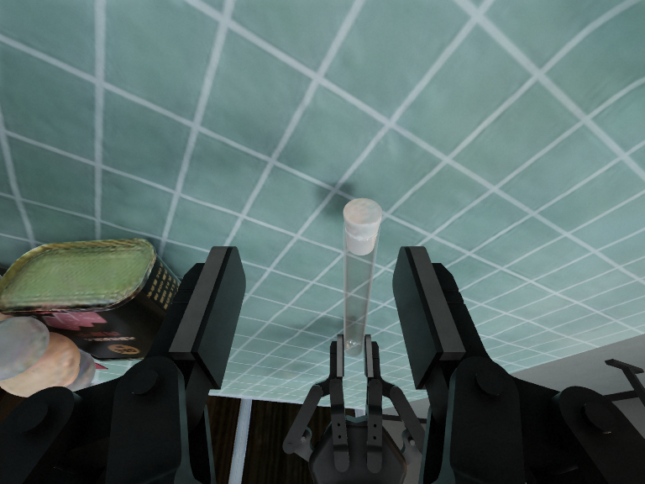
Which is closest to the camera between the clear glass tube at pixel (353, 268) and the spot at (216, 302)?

the spot at (216, 302)

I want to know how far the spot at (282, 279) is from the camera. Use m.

0.247 m

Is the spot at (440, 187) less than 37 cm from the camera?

yes

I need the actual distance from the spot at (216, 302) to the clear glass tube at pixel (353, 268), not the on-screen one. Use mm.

107 mm

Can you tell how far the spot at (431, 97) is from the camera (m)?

0.129 m

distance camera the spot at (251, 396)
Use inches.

22.6 in

